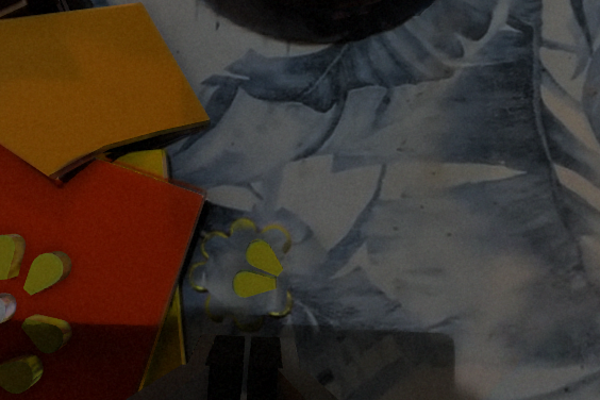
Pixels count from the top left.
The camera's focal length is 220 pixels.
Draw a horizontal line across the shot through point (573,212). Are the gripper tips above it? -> Nope
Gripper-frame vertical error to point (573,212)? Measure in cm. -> Up 4.9 cm
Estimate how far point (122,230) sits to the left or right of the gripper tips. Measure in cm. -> Left 5.6 cm
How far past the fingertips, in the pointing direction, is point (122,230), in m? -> About 0.017 m
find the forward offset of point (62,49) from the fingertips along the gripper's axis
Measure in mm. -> About 15 mm
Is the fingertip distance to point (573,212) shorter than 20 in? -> Yep
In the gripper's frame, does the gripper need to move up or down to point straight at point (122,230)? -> Up
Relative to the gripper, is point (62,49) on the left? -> Yep
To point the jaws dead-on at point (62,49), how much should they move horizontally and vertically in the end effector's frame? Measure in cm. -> Left 8.6 cm, up 12.3 cm
